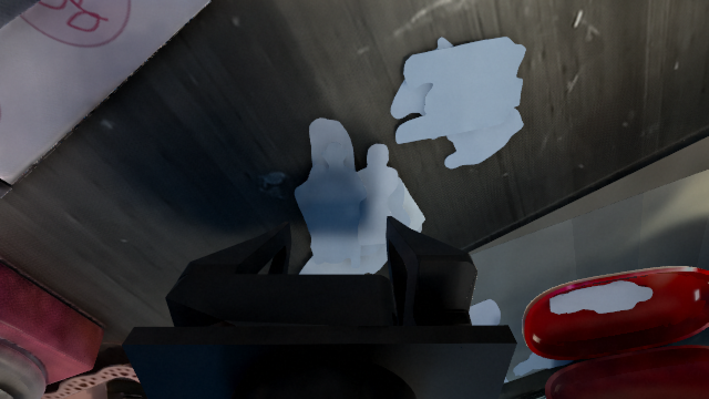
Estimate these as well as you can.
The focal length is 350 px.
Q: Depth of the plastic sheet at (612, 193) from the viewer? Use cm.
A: Close to 24.1 cm.
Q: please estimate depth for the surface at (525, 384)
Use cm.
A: I'd say 40.0 cm.
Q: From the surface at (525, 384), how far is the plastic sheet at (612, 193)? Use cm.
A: Straight line: 26.9 cm.
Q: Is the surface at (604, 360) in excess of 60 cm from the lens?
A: No
